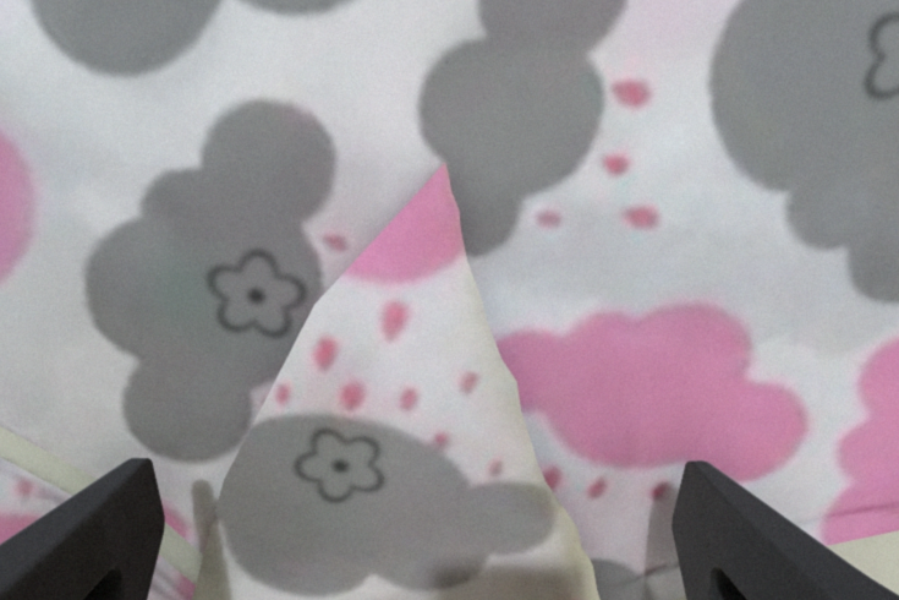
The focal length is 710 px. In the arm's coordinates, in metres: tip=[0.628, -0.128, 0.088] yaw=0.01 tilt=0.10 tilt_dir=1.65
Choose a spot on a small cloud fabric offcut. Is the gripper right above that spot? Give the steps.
Small cloud fabric offcut: pixel (406, 522)
Going straight down, the gripper lands at: (423, 443)
Gap right in the picture ≈ -0.003 m
Gap up in the picture ≈ -0.017 m
Picture right, in the arm's axes = (cos(yaw), sin(yaw)) = (cos(0.01), sin(0.01)) = (1.000, 0.010)
Picture up, in the arm's axes = (-sin(yaw), cos(yaw)) = (-0.010, 1.000)
Move = gap right · picture right + gap up · picture up = -0.003 · (1.000, 0.010) + (-0.017) · (-0.010, 1.000) = (-0.003, -0.017) m
New position = tip + move = (0.628, -0.128) + (-0.003, -0.017) = (0.625, -0.145) m
Distance to move = √((-0.003)² + (-0.017)²) = 0.017 m
Lined up (within 0.02 m)? 0.017 < 0.02, so yes
